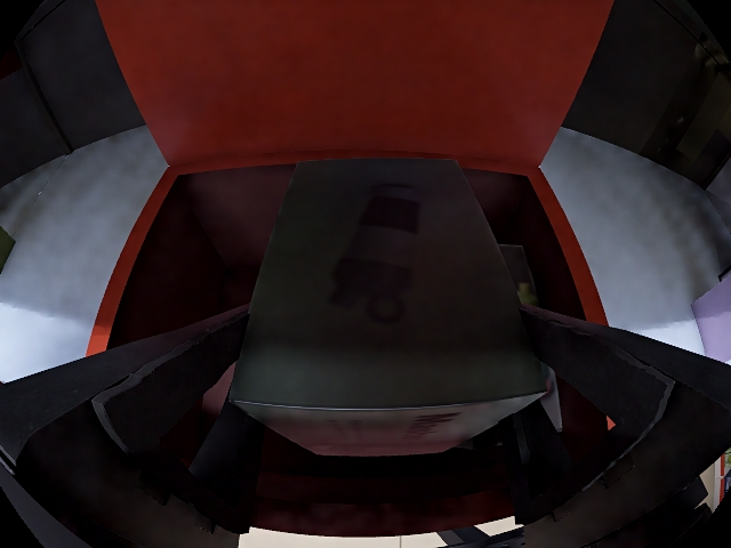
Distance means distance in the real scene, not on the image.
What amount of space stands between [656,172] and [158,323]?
0.855m

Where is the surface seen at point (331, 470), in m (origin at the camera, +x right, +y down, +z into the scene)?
(-0.022, 0.127, 0.157)

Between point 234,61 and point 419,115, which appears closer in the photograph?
point 234,61

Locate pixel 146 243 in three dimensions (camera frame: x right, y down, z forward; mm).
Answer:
(-117, -16, 125)

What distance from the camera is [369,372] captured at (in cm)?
5.8

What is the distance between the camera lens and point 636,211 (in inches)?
12.09

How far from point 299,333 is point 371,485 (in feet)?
0.404

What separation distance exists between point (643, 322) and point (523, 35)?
0.315 metres

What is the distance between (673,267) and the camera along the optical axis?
0.835ft

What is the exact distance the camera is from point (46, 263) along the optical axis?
9.28 inches

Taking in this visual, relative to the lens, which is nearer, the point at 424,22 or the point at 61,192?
the point at 424,22

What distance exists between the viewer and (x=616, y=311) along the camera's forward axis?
221mm

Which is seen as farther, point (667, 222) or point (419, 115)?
point (667, 222)

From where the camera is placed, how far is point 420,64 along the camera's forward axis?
0.322 feet

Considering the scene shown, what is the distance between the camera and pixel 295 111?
11.9 cm

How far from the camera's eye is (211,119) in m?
0.117

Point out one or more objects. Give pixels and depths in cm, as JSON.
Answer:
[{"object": "masher carton", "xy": [344, 315], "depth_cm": 6.8}]

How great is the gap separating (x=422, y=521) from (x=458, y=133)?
0.524 ft
